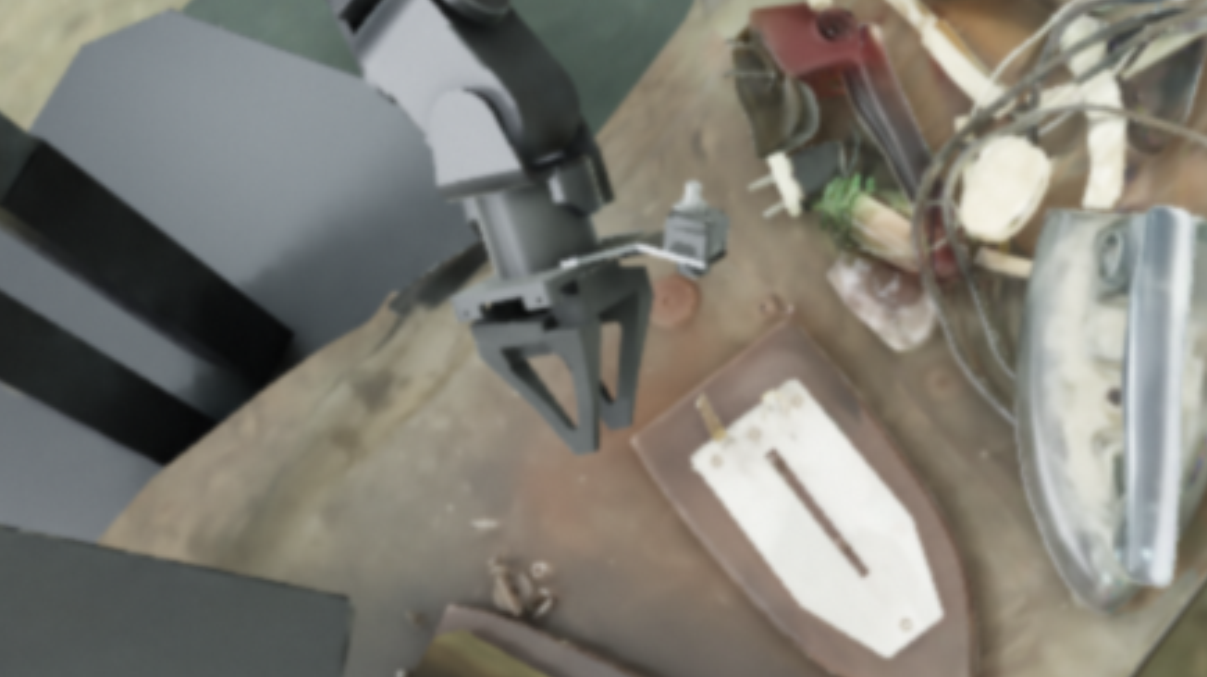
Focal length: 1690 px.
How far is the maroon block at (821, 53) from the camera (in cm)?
107.6
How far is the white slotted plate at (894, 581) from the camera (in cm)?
99.8
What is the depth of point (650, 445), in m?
0.995
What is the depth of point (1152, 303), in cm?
86.8
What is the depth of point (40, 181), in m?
1.078
